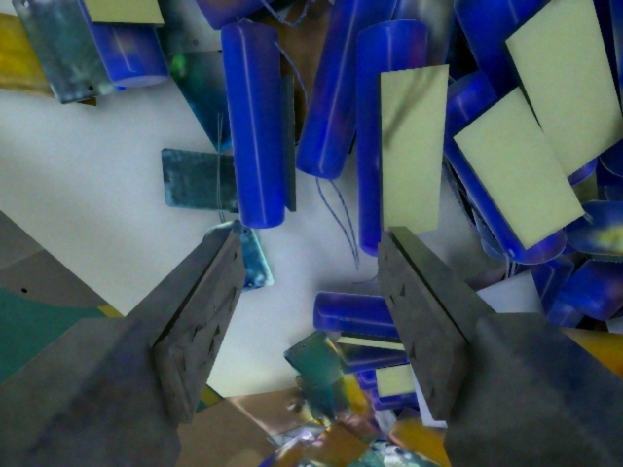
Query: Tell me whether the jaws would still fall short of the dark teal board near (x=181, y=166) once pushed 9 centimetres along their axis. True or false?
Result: false
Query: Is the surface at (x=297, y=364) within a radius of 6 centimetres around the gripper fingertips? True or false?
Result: false
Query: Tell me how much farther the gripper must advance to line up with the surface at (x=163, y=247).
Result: 5.3 centimetres
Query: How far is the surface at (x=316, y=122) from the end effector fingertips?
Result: 4.7 centimetres
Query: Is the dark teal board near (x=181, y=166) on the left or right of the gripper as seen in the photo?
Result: left
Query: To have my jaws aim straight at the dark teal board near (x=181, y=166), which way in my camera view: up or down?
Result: up
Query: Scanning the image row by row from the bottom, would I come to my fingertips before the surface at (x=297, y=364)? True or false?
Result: false
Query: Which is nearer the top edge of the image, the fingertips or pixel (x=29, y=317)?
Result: the fingertips
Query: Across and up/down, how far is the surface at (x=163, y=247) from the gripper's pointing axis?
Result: 6.9 centimetres to the left and 2.3 centimetres down
